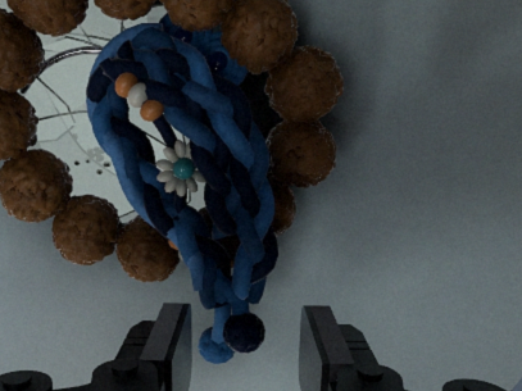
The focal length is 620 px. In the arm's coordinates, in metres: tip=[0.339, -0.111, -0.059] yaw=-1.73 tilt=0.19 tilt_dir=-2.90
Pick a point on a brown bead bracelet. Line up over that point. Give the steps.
Brown bead bracelet: at (298, 78)
Going straight down, the gripper lands at: (242, 326)
Offset right in the image ≈ 0.015 m
Offset up in the image ≈ 0.061 m
Image right, in the arm's axes = (cos(yaw), sin(yaw)) = (cos(-1.73), sin(-1.73)) = (-0.159, -0.987)
Image up, in the arm's axes = (-sin(yaw), cos(yaw)) = (0.987, -0.159)
Move = offset right × image right + offset up × image up = 0.015 × (-0.159, -0.987) + 0.061 × (0.987, -0.159) = (0.058, -0.025) m
New position = tip + move = (0.339, -0.111) + (0.058, -0.025) = (0.397, -0.136) m
Length of the move = √(0.058² + (-0.025)²) = 0.063 m
Lined up before the move (within 0.02 m)? 0.063 ≥ 0.02, so no
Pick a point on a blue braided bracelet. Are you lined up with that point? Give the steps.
Blue braided bracelet: at (230, 169)
Going straight down, the gripper lands at: (242, 326)
Offset right in the image ≈ -0.002 m
Offset up in the image ≈ 0.040 m
Image right, in the arm's axes = (cos(yaw), sin(yaw)) = (cos(-1.73), sin(-1.73)) = (-0.159, -0.987)
Image up, in the arm's axes = (-sin(yaw), cos(yaw)) = (0.987, -0.159)
Move = offset right × image right + offset up × image up = -0.002 × (-0.159, -0.987) + 0.040 × (0.987, -0.159) = (0.040, -0.004) m
New position = tip + move = (0.339, -0.111) + (0.040, -0.004) = (0.379, -0.115) m
Length of the move = √(0.040² + (-0.004)²) = 0.040 m
Lined up (within 0.02 m)? 0.040 ≥ 0.02, so no
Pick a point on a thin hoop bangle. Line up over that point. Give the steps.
Thin hoop bangle: at (54, 60)
Going straight down, the gripper lands at: (242, 326)
Offset right in the image ≈ -0.047 m
Offset up in the image ≈ 0.062 m
Image right, in the arm's axes = (cos(yaw), sin(yaw)) = (cos(-1.73), sin(-1.73)) = (-0.159, -0.987)
Image up, in the arm's axes = (-sin(yaw), cos(yaw)) = (0.987, -0.159)
Move = offset right × image right + offset up × image up = -0.047 × (-0.159, -0.987) + 0.062 × (0.987, -0.159) = (0.069, 0.037) m
New position = tip + move = (0.339, -0.111) + (0.069, 0.037) = (0.408, -0.074) m
Length of the move = √(0.069² + 0.037²) = 0.078 m
Lined up before the move (within 0.02 m)? 0.078 ≥ 0.02, so no
